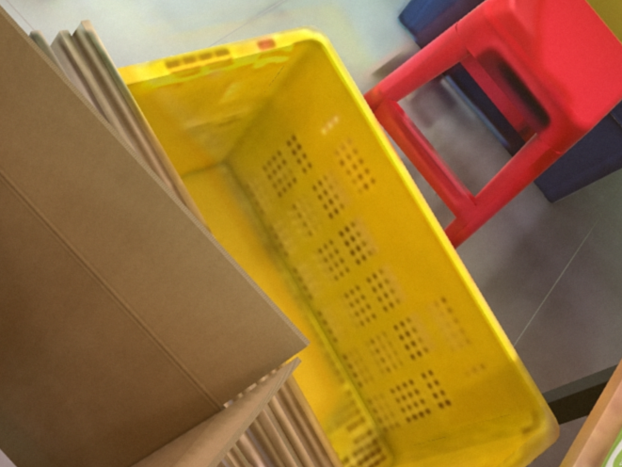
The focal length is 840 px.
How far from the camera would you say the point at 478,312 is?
1.018 meters

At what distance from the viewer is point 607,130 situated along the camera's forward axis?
166.8 centimetres

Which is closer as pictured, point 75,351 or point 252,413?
point 252,413

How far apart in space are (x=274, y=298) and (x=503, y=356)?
0.365 meters

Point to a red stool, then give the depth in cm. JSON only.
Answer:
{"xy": [572, 68], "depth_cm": 129.3}

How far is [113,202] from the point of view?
0.419m

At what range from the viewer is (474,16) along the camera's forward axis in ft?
4.157

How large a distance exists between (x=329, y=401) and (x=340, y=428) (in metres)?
0.041

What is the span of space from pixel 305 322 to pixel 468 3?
32.66 inches

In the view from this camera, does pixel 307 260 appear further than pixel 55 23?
No

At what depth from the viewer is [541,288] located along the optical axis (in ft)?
5.616

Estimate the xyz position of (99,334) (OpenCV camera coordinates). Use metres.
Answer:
(-0.127, 0.060, 0.502)

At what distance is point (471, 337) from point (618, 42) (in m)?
0.641

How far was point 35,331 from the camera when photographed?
0.551 m

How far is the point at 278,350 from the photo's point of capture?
1.337 feet

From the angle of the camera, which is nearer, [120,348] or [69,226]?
[69,226]

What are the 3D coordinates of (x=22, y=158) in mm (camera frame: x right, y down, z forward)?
(-152, -39, 444)

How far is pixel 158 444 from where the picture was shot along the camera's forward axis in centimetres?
54.0

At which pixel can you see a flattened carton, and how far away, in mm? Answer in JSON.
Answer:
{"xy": [252, 449], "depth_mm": 641}
